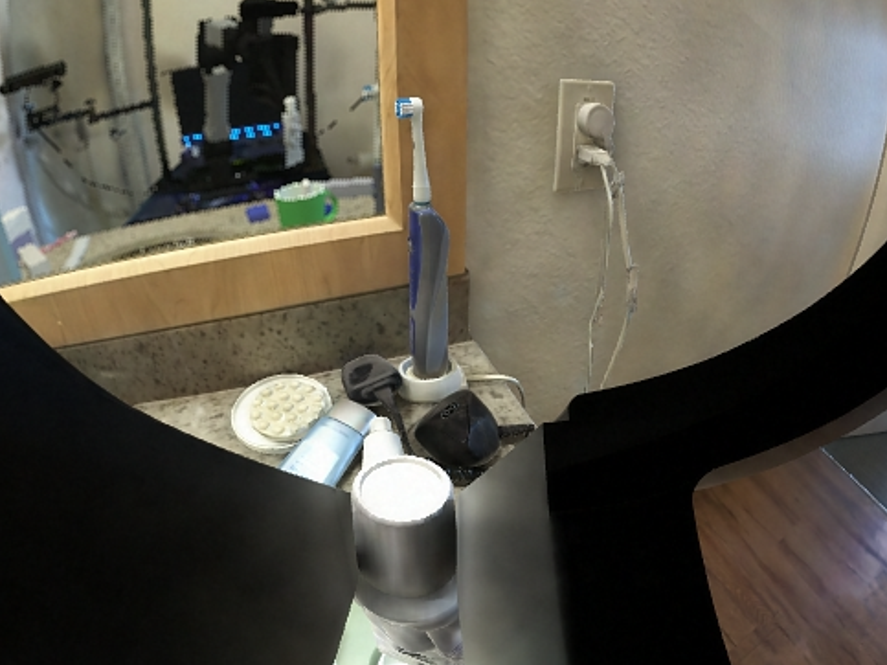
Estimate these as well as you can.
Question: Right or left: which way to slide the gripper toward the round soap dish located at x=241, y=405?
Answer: left

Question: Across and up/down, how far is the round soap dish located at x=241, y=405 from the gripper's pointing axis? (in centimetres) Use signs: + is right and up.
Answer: -18, -12

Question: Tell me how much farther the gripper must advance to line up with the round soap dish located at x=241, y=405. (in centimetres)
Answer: 27

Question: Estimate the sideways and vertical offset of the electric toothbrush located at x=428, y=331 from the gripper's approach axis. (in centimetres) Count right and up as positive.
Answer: -1, -5

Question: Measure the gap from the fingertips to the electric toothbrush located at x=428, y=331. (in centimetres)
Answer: 28

